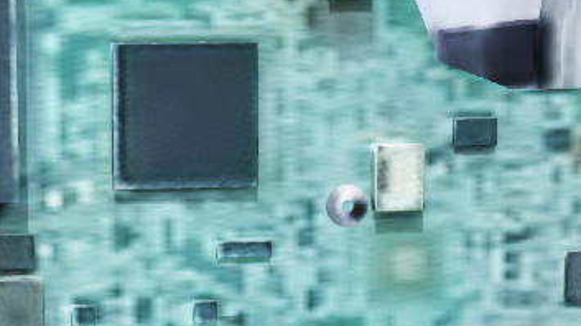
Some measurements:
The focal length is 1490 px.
How far is the spot at pixel (178, 320) located from the spot at pixel (357, 86) (cm)? A rough figure will do. 4 centimetres
Along the viewing direction, how far away is the spot at pixel (178, 320) (cm)? A rough figure will do. 18 centimetres
How far is the spot at pixel (357, 86) from me, looking through this camera (cm)? A rough figure will do. 19 centimetres
If you stretched a string from the spot at pixel (237, 107) straight to the spot at pixel (479, 241), how long would it be (cm)? A rough figure will do. 4 centimetres
What's the depth to the spot at pixel (479, 241) (cm)? A rough figure will do. 19 centimetres
Say the depth of the spot at pixel (346, 216). Answer in cm. A rough figure will do. 19 centimetres
